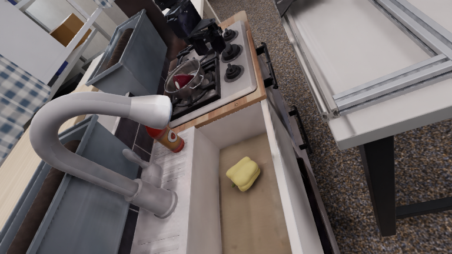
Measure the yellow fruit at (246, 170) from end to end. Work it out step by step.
Physical size ≈ 6.4 cm
Opposite edges: (231, 186), (255, 162)
Size in the image = √((255 − 231)² + (186 − 162)²) = 34 px
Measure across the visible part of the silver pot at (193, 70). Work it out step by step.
Physical size ≈ 9.1 cm
Opposite edges: (166, 92), (202, 68)
Size in the image = √((202 − 166)² + (92 − 68)²) = 43 px
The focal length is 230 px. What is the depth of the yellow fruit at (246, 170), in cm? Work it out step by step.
Depth = focal length × physical size / size in the image = 230 × 6.4 / 34 = 43.3 cm
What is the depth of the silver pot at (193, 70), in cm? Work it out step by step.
Depth = focal length × physical size / size in the image = 230 × 9.1 / 43 = 48.7 cm
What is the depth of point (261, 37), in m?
1.543
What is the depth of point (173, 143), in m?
0.433
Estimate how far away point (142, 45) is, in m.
0.551
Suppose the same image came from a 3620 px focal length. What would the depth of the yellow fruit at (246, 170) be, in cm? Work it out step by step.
Depth = focal length × physical size / size in the image = 3620 × 6.4 / 34 = 681.4 cm
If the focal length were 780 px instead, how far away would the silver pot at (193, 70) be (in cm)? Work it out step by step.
Depth = focal length × physical size / size in the image = 780 × 9.1 / 43 = 165.1 cm
